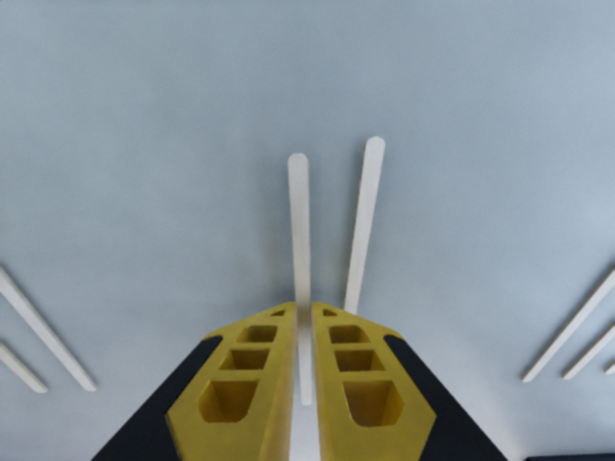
Query: Distance from the wooden stick at (301, 231) to the surface at (448, 379)?
A) 9.9 inches B) 3.3 inches C) 17.1 inches D) 5.7 inches
Result: D
Query: Looking at this photo, what's the depth of the wooden stick at (301, 231)?
A) 2.9 inches B) 5.5 inches
Result: A
Query: whats closer to the camera the surface at (448, 379) or the surface at (233, 209)
A) the surface at (233, 209) B) the surface at (448, 379)
Result: A
